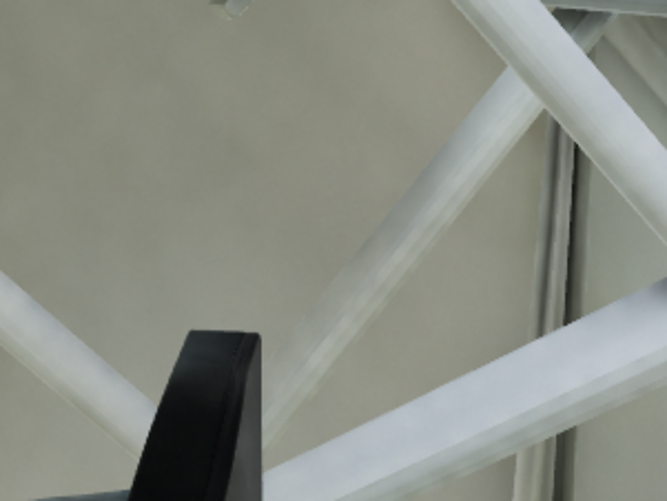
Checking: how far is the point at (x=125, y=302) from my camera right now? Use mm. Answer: 728 millimeters
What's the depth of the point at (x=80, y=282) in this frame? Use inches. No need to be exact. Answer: 28 inches
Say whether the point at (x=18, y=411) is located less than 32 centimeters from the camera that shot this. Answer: no
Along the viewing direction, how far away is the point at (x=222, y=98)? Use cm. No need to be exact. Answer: 86 centimeters
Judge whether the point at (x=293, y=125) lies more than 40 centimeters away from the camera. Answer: yes
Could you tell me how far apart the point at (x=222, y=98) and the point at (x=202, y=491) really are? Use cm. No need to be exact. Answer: 74 centimeters
